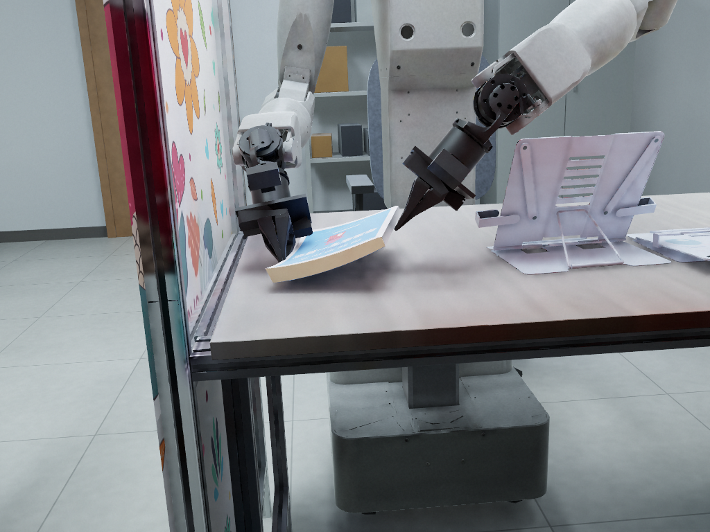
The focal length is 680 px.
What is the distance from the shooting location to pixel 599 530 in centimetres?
154.0

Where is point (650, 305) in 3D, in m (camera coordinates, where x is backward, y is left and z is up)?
(-0.760, -0.330, -0.044)

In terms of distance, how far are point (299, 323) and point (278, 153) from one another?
365mm

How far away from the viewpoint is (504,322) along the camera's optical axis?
0.726 metres

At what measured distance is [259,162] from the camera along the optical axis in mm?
992

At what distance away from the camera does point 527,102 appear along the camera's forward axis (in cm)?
87.1

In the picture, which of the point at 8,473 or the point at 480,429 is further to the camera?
the point at 8,473

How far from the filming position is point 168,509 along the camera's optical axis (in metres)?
0.738

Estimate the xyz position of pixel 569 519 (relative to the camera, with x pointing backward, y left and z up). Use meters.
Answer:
(-1.583, -0.500, -0.592)

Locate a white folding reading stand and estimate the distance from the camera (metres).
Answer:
(622, 198), 0.979 metres

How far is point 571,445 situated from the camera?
189.8 centimetres

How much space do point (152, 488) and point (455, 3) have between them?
1388 millimetres

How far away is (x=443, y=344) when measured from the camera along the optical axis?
2.372ft

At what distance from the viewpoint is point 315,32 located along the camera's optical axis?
1.403m

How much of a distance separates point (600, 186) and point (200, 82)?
655 millimetres

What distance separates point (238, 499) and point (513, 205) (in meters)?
0.535

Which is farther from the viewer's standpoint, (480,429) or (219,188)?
(480,429)

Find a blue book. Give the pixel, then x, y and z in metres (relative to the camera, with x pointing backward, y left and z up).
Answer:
(374,227), at (-0.917, -0.027, 0.052)

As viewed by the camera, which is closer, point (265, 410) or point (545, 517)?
point (545, 517)
